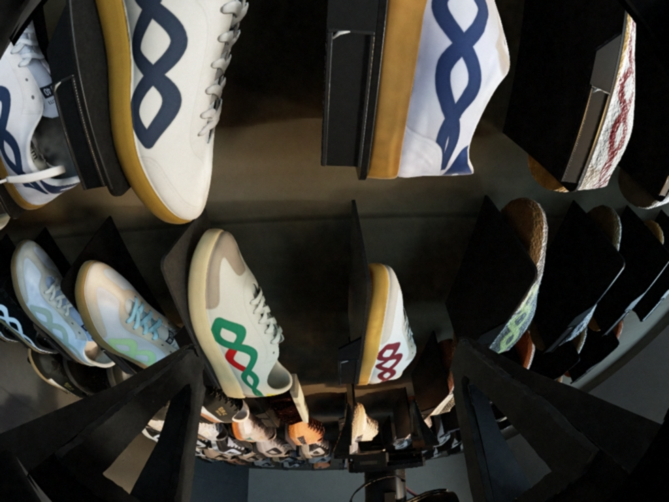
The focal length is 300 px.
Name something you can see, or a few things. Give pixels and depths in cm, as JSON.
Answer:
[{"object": "brush", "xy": [293, 409], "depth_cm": 52.0}]

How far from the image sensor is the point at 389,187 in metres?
0.319

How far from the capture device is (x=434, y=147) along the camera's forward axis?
6.22 inches

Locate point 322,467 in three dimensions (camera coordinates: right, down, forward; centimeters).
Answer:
(-6.7, 120.4, 134.5)

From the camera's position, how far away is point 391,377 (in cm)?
41.2

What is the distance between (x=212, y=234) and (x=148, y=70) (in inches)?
7.37

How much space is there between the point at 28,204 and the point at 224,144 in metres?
0.213

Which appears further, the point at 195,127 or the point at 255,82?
the point at 255,82

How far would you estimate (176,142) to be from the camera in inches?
6.25

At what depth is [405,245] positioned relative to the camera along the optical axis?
37.9 centimetres

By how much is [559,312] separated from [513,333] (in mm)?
116

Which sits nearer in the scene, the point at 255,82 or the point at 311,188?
the point at 255,82

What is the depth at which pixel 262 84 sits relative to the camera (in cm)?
23.5

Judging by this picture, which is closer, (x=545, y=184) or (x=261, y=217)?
(x=545, y=184)

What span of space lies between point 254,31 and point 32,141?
9.05 inches

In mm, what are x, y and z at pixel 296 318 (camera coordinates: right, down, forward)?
(-64, 113, 483)

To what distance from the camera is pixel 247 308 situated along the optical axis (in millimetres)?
307

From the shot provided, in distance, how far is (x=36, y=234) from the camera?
32.7 centimetres
